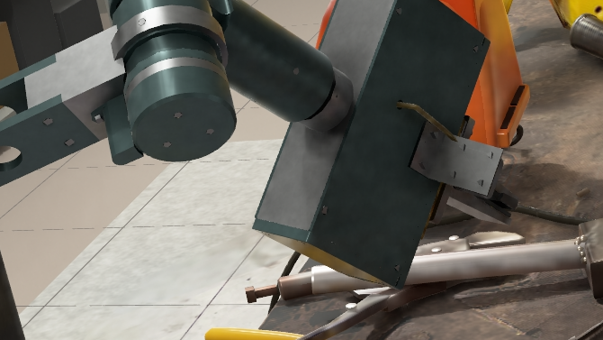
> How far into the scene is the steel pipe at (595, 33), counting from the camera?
about 1416 millimetres
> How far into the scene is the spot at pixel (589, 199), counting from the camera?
about 1122 millimetres
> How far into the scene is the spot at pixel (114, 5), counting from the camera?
about 666 millimetres
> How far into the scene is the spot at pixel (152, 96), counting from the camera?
about 615 millimetres
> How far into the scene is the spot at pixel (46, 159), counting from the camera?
about 672 millimetres
